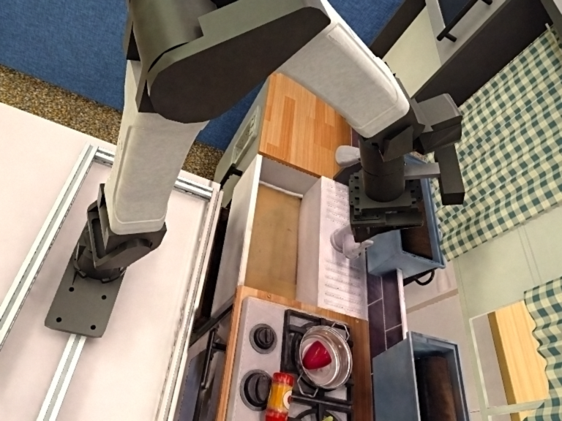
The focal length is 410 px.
Work out which of the spot at pixel 317,110 and the stove knob at 266,338 is closer to the camera.
[a] the stove knob at 266,338
[b] the spot at pixel 317,110
=> a
Please verify whether the lens is less than 40 inches from the spot at pixel 416,204.
[a] Yes
[b] No
=> a
Find the distance between the silver pot at 339,366 and the stove knob at 266,338.
[a] 5.4 inches
[b] 3.5 inches
=> a
Which is nearer in depth, the spot at pixel 125,12 or the red toy vegetable at 317,350?
[a] the red toy vegetable at 317,350
[b] the spot at pixel 125,12
=> a
Estimate how far from the lens the silver pot at 339,366 is.
[a] 13.8 inches
[b] 26.7 inches
=> b
What's the depth to the spot at pixel 55,6?
[a] 22.9 inches
[b] 43.9 inches
=> b
please estimate depth for the spot at pixel 405,324
[a] 15.1 inches
[b] 8.1 inches
[c] 28.0 inches
[d] 4.4 inches
=> c
